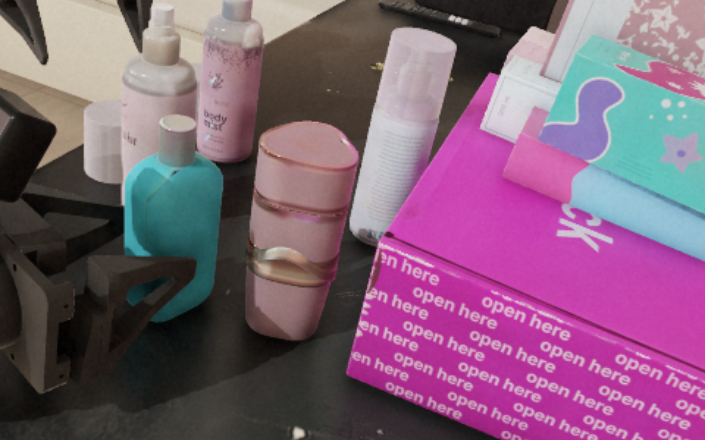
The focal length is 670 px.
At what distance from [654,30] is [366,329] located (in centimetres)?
29.7

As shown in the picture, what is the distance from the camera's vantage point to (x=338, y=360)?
1.482 feet

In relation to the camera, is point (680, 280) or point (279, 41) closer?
point (680, 280)

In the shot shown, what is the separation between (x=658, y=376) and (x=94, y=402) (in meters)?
0.312

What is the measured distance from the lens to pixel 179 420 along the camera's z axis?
15.43 inches

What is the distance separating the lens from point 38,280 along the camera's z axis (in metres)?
0.323

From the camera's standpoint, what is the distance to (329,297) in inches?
19.80

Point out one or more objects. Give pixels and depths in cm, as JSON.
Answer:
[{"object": "pink spray bottle", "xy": [235, 31], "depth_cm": 56.3}, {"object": "colorful printed box", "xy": [629, 110], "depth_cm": 41.2}, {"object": "large magenta cardboard box", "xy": [595, 379], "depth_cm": 36.6}]

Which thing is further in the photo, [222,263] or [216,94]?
[216,94]

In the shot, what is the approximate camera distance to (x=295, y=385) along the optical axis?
428 millimetres

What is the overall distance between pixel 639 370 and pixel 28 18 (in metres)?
0.474

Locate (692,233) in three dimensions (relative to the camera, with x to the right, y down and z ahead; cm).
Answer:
(22.6, 0.9, 43.8)

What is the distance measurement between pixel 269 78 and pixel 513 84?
0.392m

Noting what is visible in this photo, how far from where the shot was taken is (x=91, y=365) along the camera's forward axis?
1.173 ft

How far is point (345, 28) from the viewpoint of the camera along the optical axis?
1032 millimetres

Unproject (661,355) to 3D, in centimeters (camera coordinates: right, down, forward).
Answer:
(16.4, 7.2, 35.1)

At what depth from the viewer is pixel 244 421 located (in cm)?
39.8

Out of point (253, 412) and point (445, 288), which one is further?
point (253, 412)
